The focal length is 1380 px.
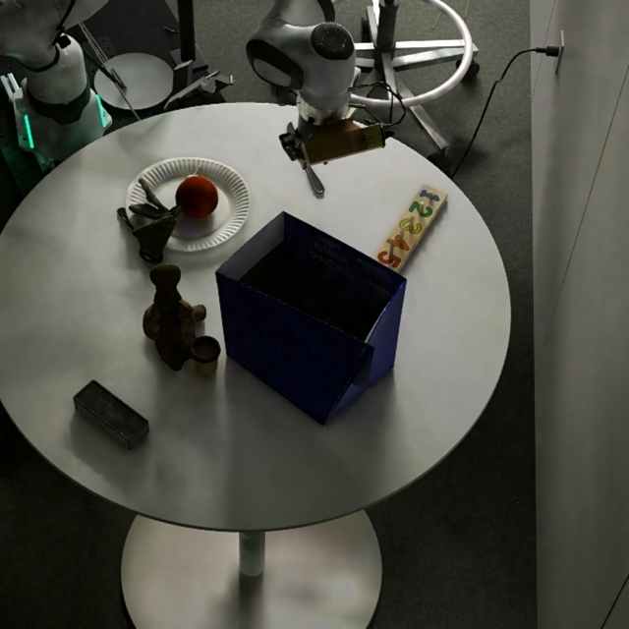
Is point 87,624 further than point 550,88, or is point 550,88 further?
point 550,88

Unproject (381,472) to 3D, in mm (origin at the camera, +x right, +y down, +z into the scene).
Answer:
(107, 250, 2177)

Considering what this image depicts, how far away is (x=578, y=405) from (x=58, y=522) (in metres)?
1.27

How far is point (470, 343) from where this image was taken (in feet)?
7.64

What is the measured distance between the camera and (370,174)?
100.30 inches

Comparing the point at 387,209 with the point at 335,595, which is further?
the point at 335,595

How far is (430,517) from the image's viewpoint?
10.940 ft

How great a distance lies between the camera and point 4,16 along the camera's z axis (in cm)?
235.5

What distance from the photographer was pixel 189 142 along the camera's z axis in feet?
8.47

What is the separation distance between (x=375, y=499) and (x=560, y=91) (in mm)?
1755

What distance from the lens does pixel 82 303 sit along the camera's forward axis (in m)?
2.35

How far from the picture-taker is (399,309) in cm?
215.9

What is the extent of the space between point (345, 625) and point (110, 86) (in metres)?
1.32

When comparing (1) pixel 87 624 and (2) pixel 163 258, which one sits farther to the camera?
(1) pixel 87 624

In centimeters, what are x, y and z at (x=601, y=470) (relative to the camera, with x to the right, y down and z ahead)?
(54.2, 29.4, 259.2)

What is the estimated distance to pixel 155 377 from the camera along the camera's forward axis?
89.32 inches

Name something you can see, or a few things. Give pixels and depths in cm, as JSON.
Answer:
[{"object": "stool", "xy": [382, 43], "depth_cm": 391.9}, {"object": "blue box", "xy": [354, 319], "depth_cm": 227.9}, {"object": "wooden peg board", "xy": [423, 200], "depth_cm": 249.5}, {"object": "brown toy moose", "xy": [174, 337], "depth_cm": 223.5}, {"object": "black block", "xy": [124, 432], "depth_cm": 217.0}]

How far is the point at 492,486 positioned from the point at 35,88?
1.53m
